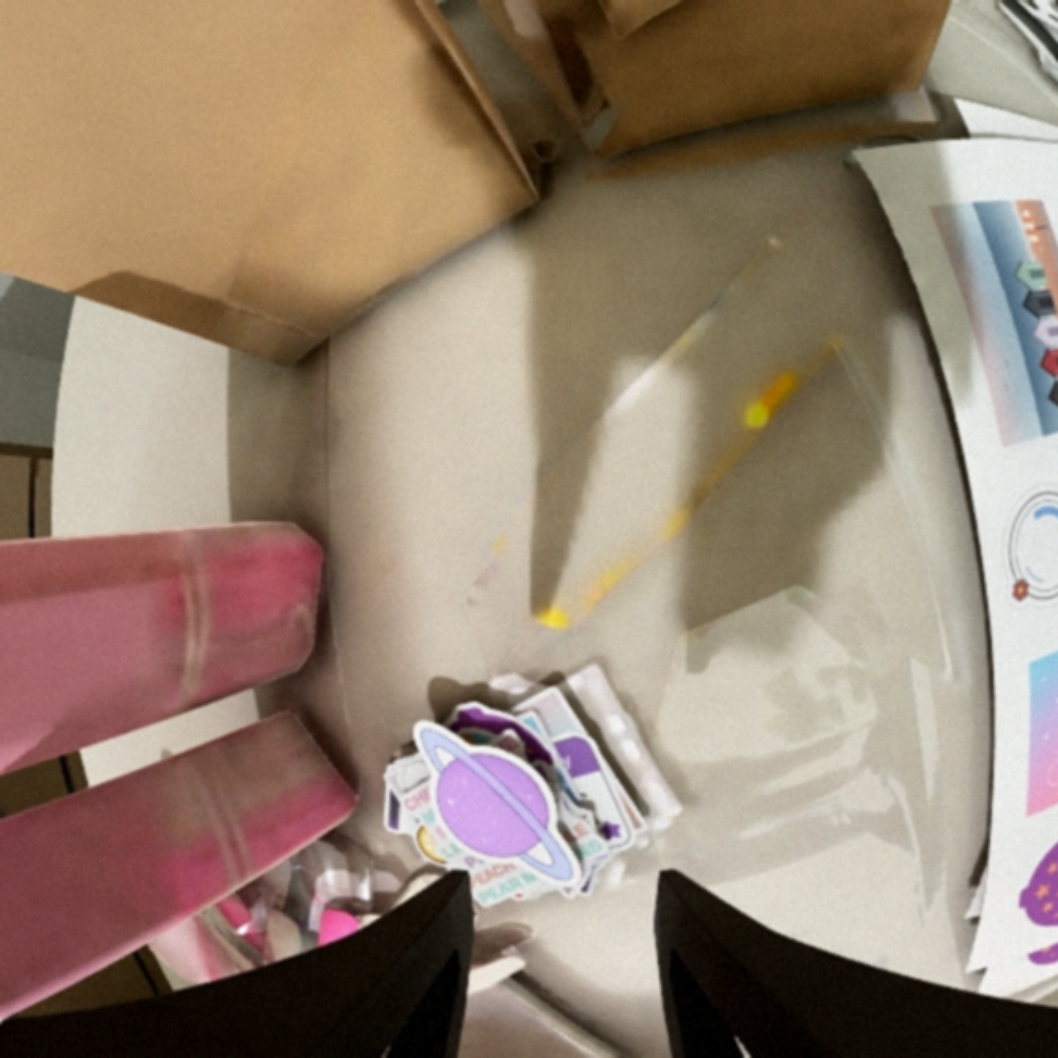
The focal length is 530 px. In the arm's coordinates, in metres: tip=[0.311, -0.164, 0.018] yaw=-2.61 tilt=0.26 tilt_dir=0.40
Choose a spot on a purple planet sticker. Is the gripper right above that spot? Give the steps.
Purple planet sticker: at (482, 788)
Spot straight below the gripper: (604, 808)
Offset right in the image ≈ -0.028 m
Offset up in the image ≈ 0.004 m
Image right, in the arm's axes = (cos(yaw), sin(yaw)) = (cos(-2.61), sin(-2.61)) = (-0.862, -0.507)
Image up, in the arm's axes = (-sin(yaw), cos(yaw)) = (0.507, -0.862)
Move = offset right × image right + offset up × image up = -0.028 × (-0.862, -0.507) + 0.004 × (0.507, -0.862) = (0.026, 0.011) m
Target = tip + move = (0.311, -0.164) + (0.026, 0.011) = (0.337, -0.153) m
Distance to move = √(0.026² + 0.011²) = 0.028 m
Lined up (within 0.02 m)? 0.028 ≥ 0.02, so no
